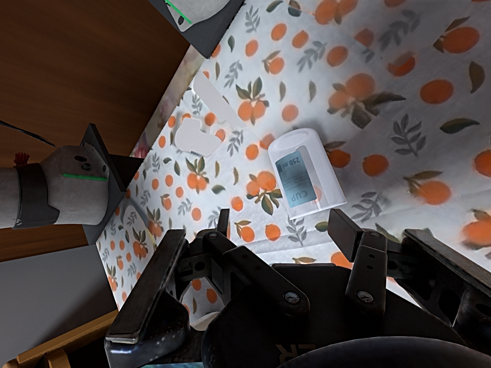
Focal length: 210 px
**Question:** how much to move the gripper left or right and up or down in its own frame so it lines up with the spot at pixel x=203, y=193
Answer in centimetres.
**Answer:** Aligning the claw with the spot at pixel x=203, y=193 in the end effector's frame takes 8.8cm left and 3.6cm down.

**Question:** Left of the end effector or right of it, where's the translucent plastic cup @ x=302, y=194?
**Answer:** Looks like right.

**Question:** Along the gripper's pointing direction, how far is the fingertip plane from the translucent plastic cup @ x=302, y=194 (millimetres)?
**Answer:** Approximately 21mm.

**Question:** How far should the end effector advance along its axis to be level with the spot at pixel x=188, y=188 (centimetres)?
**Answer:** Estimated 17.6cm.

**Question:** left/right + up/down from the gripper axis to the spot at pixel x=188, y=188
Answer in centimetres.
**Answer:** It's 11.6cm left and 3.5cm down in the gripper's frame.

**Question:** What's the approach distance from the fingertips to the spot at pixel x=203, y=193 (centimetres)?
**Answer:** 15.6cm.

